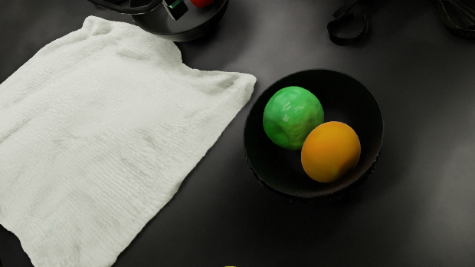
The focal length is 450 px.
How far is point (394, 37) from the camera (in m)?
0.693
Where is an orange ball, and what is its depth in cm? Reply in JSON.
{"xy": [321, 148], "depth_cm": 50.3}
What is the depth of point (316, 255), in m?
0.538
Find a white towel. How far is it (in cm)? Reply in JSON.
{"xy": [146, 128], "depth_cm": 66.1}
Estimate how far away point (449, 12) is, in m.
0.703
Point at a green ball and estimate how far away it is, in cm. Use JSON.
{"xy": [289, 132], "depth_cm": 54.0}
